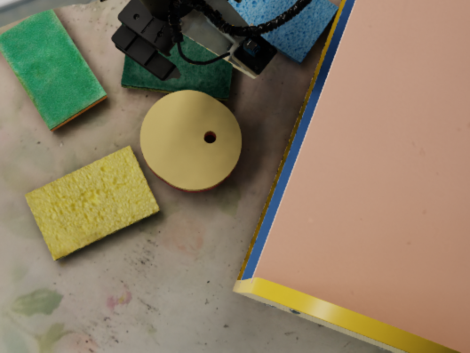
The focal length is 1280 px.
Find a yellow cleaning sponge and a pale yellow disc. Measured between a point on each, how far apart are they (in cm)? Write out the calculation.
Yellow cleaning sponge: at (90, 219), depth ≈ 131.6 cm
Pale yellow disc: at (175, 125), depth ≈ 132.0 cm
Gap across the image ≈ 13.0 cm
Depth gap = 132.0 − 131.6 = 0.4 cm
Total distance = √(gap across the image² + depth gap²) = √(13.0² + 0.4²) = 13.0 cm
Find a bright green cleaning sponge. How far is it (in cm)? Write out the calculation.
Location: (21, 46)
Opposite edges: (21, 21), (79, 114)
Size in the image = √((79 − 21)² + (114 − 21)²) = 110 px
True size ≈ 11.7 cm
Depth = focal length × true size / size in the image = 1280 × 11.7 / 110 = 136.1 cm
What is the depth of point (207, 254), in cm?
133.4
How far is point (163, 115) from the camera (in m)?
1.321
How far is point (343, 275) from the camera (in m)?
0.939
